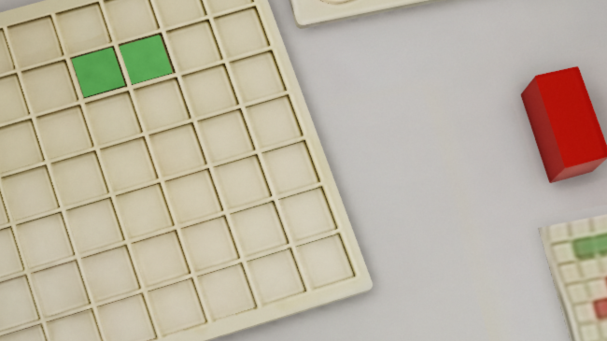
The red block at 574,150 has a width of 3.8 centimetres.
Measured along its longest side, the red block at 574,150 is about 6.1 centimetres.
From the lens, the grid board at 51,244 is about 74.8 centimetres away.
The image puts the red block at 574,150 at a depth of 74.9 centimetres.
